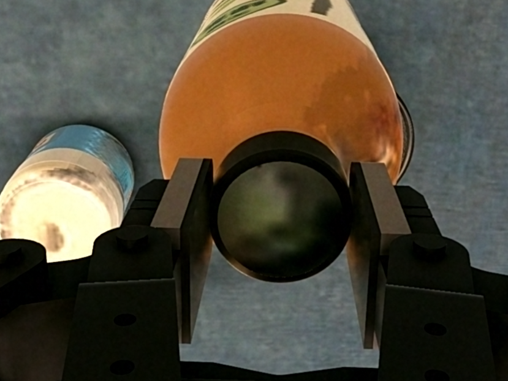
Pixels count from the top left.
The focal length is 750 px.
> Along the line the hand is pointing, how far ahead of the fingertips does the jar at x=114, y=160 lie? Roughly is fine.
around 33 cm
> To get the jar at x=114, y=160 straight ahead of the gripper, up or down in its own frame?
down
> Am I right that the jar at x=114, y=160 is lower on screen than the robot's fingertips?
no
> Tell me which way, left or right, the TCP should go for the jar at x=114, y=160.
left
